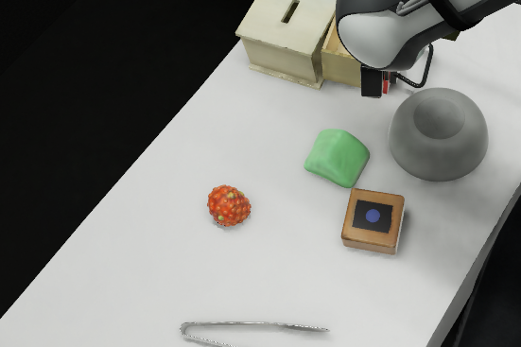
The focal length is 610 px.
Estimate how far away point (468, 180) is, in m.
1.000
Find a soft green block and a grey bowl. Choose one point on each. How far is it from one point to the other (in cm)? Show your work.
Soft green block: at (330, 159), depth ≈ 98.4 cm
Grey bowl: at (423, 137), depth ≈ 97.3 cm
Offset in the image plane ≈ 15.3 cm
Depth offset = 98.4 − 97.3 = 1.1 cm
Total distance = √(offset in the image plane² + depth offset²) = √(15.3² + 1.1²) = 15.3 cm
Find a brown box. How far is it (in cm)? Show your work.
Location: (384, 215)
Edge pixels: (367, 250), (378, 192)
Span in the image = √((378 − 367)² + (250 − 192)²) = 59 px
True span ≈ 9.3 cm
Depth = focal length × true span ÷ span in the image = 610 × 9.3 ÷ 59 = 96.2 cm
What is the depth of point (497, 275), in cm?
86.4
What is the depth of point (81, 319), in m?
0.968
